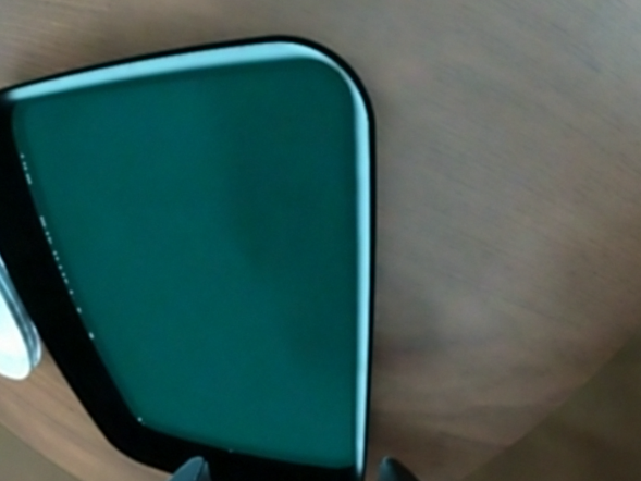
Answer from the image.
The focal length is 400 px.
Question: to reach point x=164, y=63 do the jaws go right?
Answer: No

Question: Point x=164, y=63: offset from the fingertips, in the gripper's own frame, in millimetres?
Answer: Left by 41 millimeters, up by 118 millimeters, forward by 44 millimeters

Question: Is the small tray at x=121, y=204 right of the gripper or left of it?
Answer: Left

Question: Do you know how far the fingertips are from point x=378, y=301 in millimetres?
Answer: 91 millimeters

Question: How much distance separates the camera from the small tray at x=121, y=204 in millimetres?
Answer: 169 millimeters

